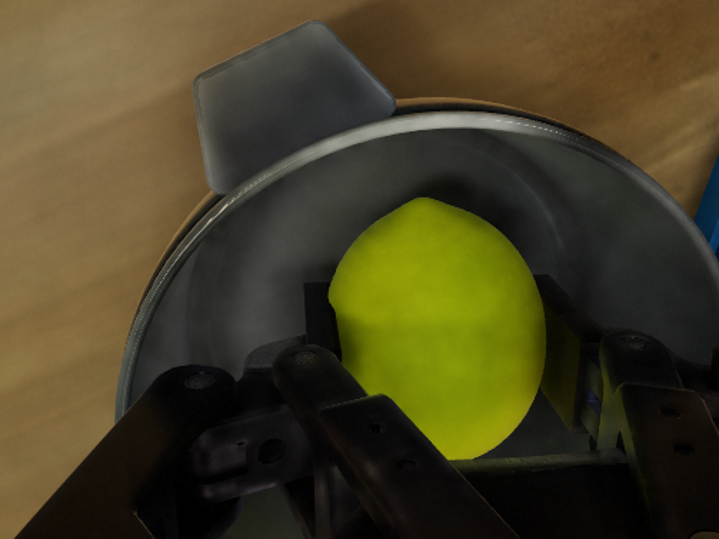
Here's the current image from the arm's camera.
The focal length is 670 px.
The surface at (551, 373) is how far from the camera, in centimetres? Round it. 15
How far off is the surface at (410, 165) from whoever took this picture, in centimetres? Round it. 18
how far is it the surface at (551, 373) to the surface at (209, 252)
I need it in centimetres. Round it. 9
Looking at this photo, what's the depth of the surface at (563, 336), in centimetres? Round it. 14
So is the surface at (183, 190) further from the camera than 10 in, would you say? No.
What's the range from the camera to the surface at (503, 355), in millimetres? 140
